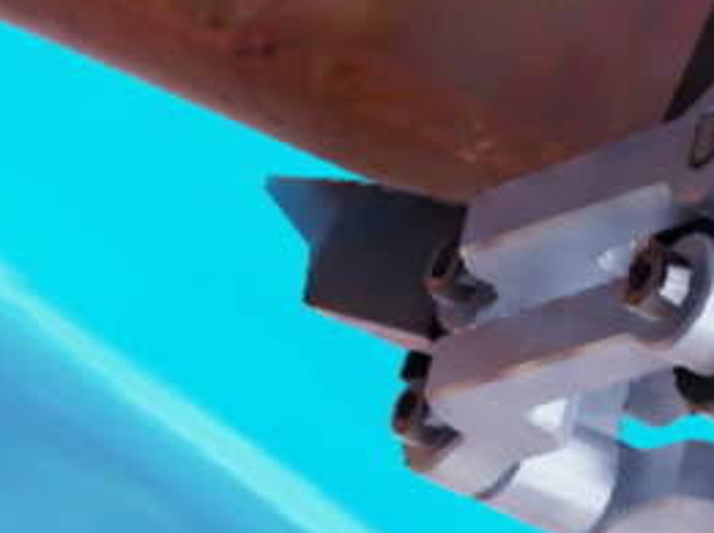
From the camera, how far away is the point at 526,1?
514mm

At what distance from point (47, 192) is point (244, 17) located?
7.9 centimetres

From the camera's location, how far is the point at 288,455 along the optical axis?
1.932 feet

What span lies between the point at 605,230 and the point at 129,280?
143 millimetres

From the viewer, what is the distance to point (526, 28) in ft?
1.689

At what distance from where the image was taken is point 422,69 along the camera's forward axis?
1.707ft

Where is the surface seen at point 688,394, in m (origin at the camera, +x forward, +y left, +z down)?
(0.443, -0.026, 0.010)

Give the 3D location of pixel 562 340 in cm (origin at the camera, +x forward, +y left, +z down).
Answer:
(45.1, -1.6, 0.6)

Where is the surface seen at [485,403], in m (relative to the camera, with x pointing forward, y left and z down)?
(0.465, -0.011, 0.011)

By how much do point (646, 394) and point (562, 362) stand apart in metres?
0.039

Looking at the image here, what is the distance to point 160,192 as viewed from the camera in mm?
600

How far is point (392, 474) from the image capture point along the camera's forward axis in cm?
58.8

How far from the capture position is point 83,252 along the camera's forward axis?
597 mm

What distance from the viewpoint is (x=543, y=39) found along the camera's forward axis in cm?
51.5

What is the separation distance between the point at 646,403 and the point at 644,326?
1.94 inches

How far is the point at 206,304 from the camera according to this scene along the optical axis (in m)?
0.595
